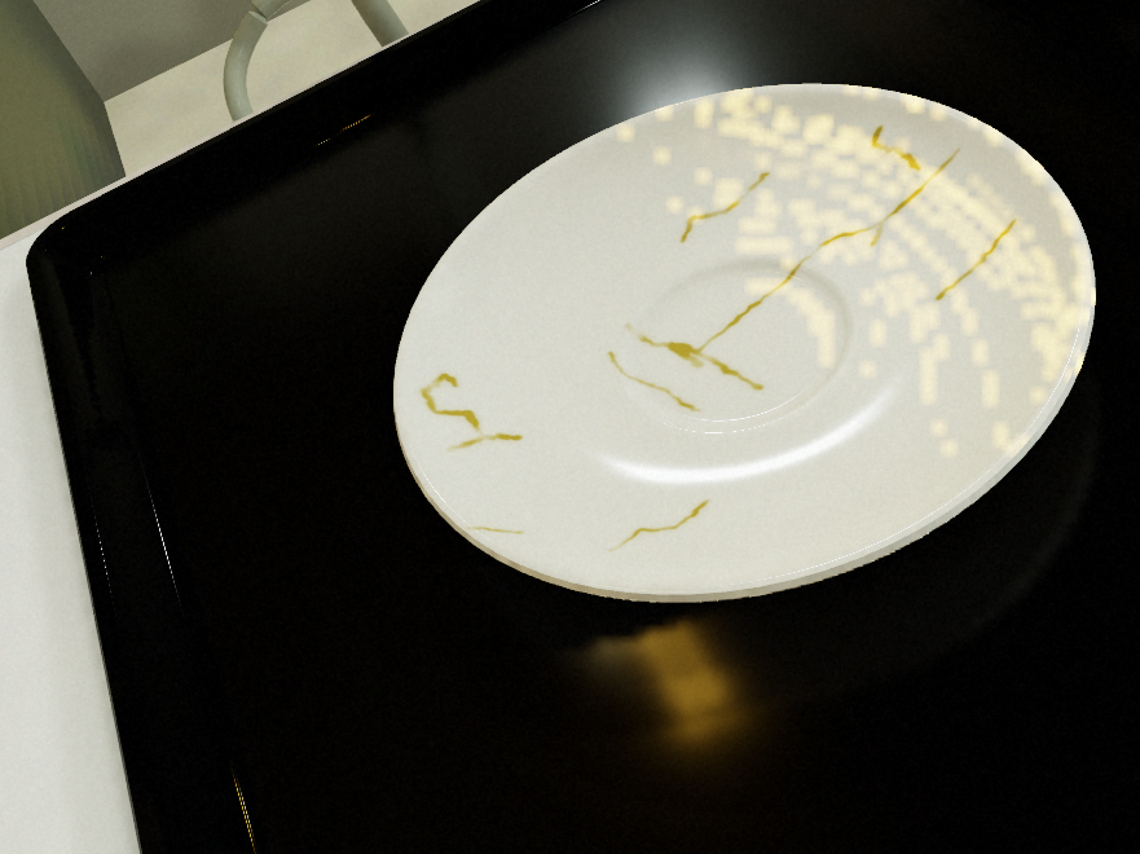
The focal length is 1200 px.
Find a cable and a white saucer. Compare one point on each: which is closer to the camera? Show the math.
Cable: at (382, 27), depth ≈ 45.3 cm
White saucer: at (773, 352), depth ≈ 27.3 cm
Comparison: 27.3 < 45.3
Closer: white saucer
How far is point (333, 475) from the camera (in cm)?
29.1
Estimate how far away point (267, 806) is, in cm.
23.3
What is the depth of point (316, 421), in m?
0.306
